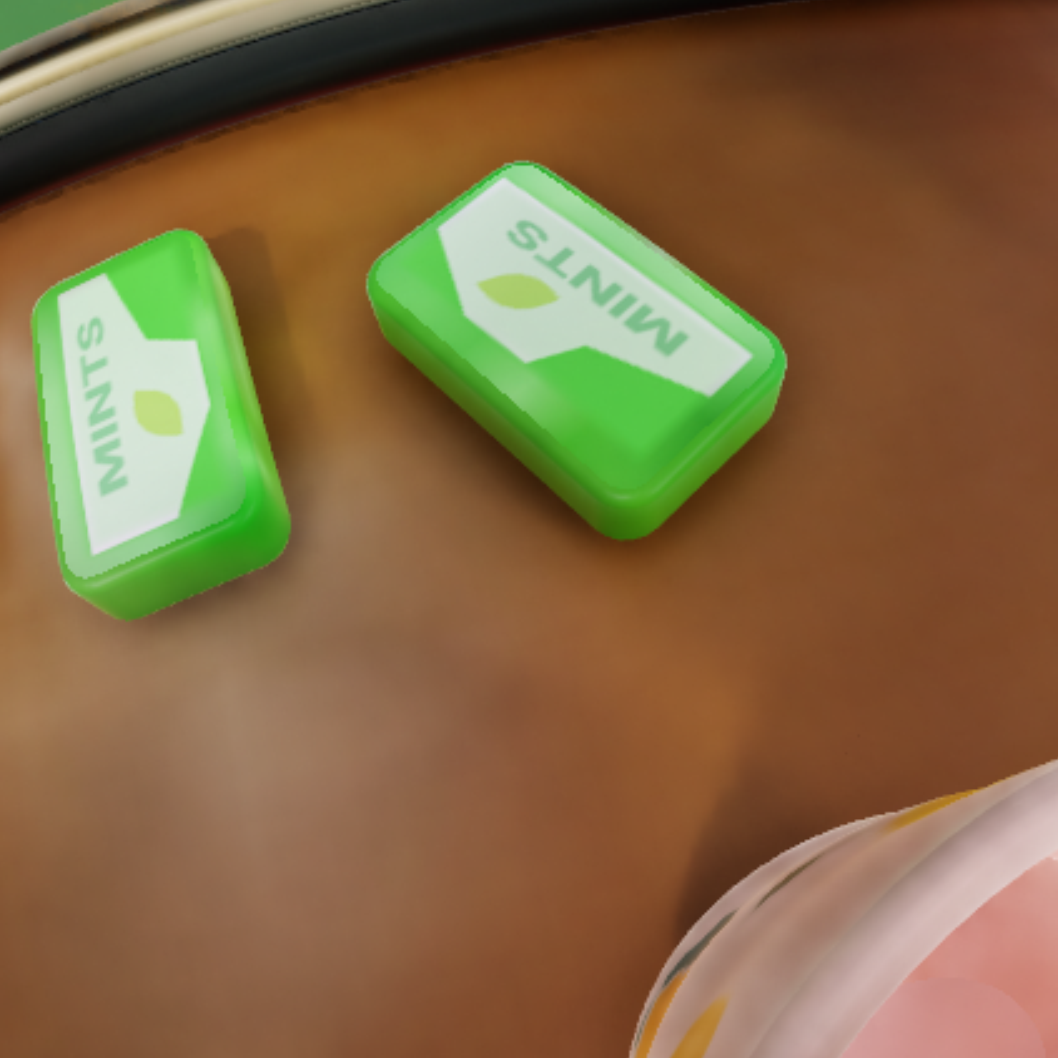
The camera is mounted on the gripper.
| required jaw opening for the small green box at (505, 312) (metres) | 0.054 |
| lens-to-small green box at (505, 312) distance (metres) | 0.190 |
